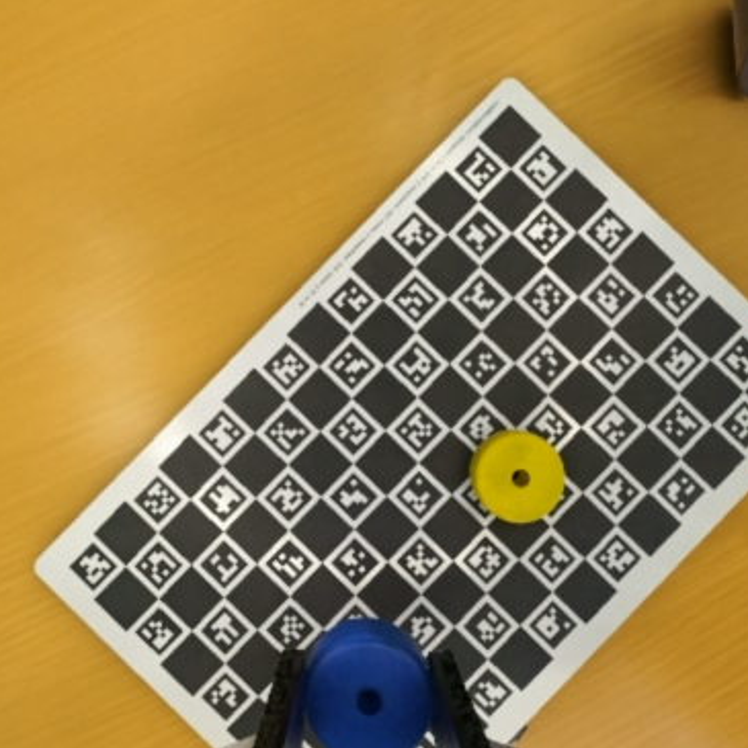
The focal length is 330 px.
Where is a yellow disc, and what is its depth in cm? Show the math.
Pixel: (505, 503)
Opposite edges: (483, 441), (552, 510)
Span in pixels = √((552 - 483)² + (510 - 441)²) = 98 px
Physical span ≈ 3.8 cm
Distance = focal length × physical span / span in pixels = 330 × 3.8 / 98 = 12.8 cm
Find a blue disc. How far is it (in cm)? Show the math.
Pixel: (343, 705)
Opposite edges: (303, 690), (431, 690)
Span in pixels = 431 - 303 = 128 px
Physical span ≈ 3.7 cm
Distance = focal length × physical span / span in pixels = 330 × 3.7 / 128 = 9.5 cm
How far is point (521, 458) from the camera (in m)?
0.132
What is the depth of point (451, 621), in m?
0.141
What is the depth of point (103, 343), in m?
0.147
